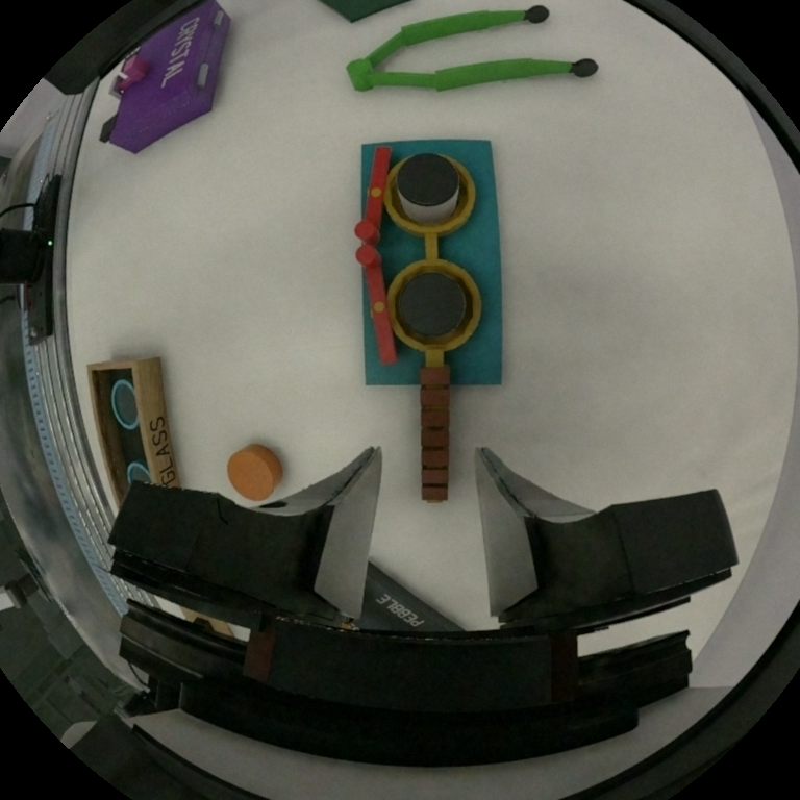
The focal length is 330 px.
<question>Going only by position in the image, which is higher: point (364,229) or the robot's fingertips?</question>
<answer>point (364,229)</answer>
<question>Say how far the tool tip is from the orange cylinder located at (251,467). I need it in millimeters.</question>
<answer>121 millimeters</answer>
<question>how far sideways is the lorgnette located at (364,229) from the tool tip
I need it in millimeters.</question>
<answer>left by 35 millimeters</answer>
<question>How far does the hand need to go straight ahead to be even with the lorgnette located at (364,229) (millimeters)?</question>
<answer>70 millimeters</answer>
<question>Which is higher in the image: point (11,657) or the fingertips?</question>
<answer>the fingertips</answer>
